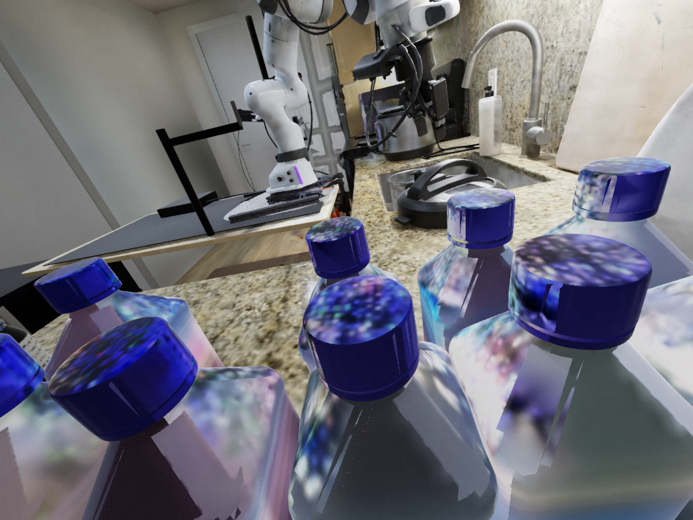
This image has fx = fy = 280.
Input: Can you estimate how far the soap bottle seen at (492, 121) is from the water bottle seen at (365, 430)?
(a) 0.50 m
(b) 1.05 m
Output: b
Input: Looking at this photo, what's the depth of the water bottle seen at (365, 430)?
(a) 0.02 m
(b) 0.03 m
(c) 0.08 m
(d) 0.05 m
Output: c
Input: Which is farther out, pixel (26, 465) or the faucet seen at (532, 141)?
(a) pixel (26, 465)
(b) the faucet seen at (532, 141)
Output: b
